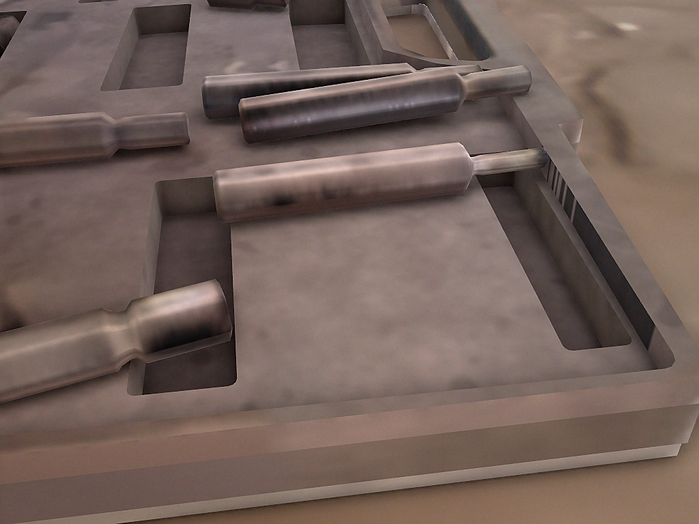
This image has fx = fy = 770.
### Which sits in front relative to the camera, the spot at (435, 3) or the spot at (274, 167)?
The spot at (274, 167)

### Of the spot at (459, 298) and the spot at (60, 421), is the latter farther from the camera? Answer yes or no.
No

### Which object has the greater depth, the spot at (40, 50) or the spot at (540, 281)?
The spot at (40, 50)

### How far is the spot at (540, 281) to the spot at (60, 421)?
0.097 m

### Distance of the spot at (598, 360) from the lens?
0.129 m

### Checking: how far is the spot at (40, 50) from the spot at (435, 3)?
0.137 m

